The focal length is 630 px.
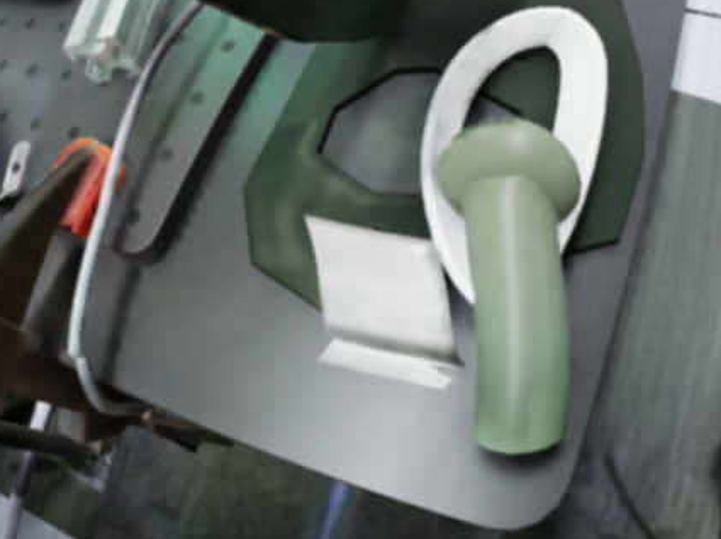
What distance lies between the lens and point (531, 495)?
0.17m

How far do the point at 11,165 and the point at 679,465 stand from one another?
1001mm

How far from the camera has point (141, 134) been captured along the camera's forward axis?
0.23 metres

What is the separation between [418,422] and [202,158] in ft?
0.39

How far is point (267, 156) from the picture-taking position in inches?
8.61

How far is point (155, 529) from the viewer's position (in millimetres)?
1033

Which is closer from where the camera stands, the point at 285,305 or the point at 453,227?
the point at 453,227

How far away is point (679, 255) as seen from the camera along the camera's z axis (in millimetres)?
1012

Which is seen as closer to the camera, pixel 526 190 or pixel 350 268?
pixel 526 190

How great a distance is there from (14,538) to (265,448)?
3.961 ft

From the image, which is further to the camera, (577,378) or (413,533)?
(413,533)

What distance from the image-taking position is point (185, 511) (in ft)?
3.39

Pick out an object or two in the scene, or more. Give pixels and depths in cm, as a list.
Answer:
- handle (513,175): 16.1 cm

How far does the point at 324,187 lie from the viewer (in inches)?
8.24

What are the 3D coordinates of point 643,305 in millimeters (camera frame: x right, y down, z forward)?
(484, 62, 995)

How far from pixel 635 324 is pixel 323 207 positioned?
36.29 inches

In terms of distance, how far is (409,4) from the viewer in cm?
23.2

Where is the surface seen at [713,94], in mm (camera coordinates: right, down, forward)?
(714, -375, 1110)
